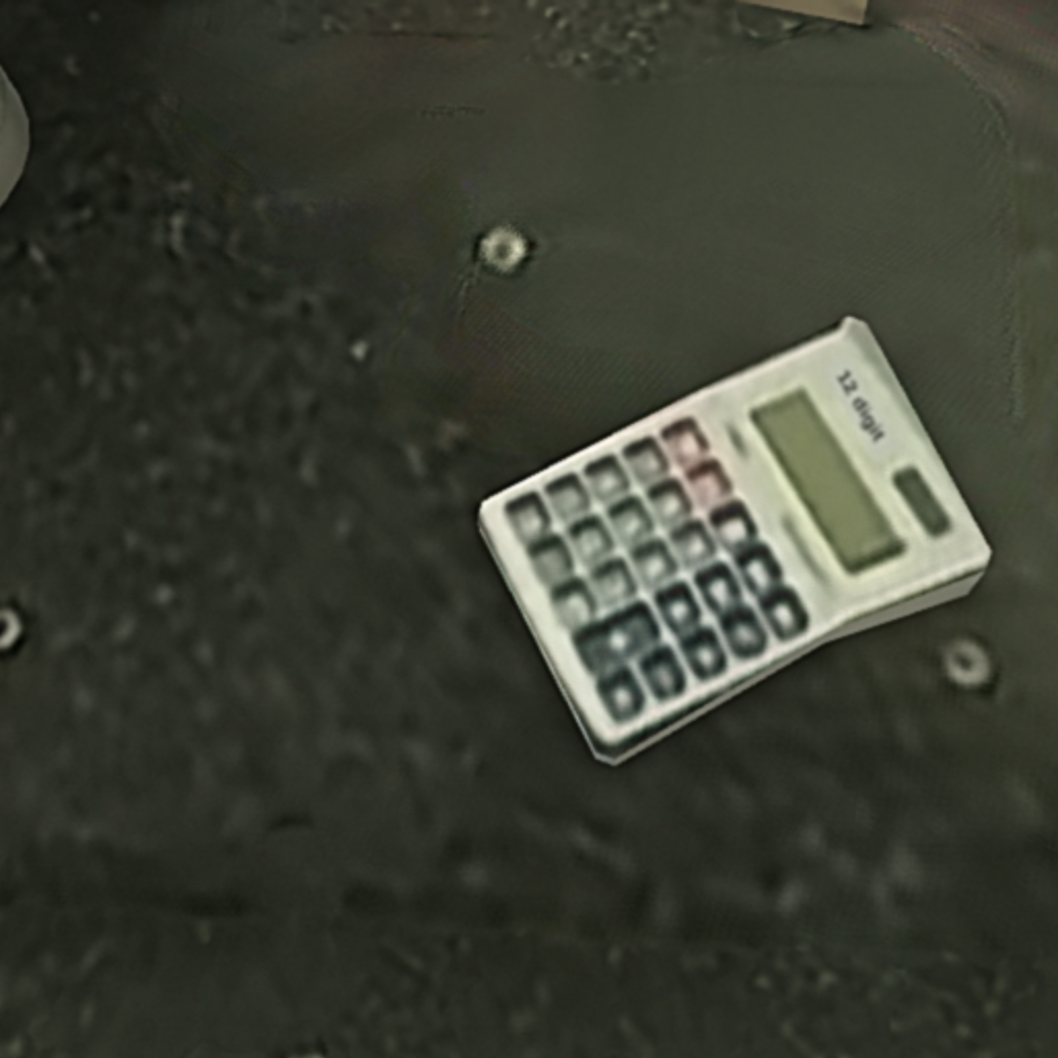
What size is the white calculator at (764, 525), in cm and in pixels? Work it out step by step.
Physical size ≈ 13.4 cm
Opposite edges: (537, 640), (932, 442)
Apparent size = √((932 - 537)² + (640 - 442)²) = 442 px
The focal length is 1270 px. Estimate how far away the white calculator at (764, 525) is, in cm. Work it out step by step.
Depth = focal length × physical size / apparent size = 1270 × 13.4 / 442 = 38.5 cm
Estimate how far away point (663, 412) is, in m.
0.400
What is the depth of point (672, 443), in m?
0.397
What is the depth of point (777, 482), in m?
0.390
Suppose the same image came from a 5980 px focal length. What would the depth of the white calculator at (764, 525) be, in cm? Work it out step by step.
Depth = focal length × physical size / apparent size = 5980 × 13.4 / 442 = 181.3 cm
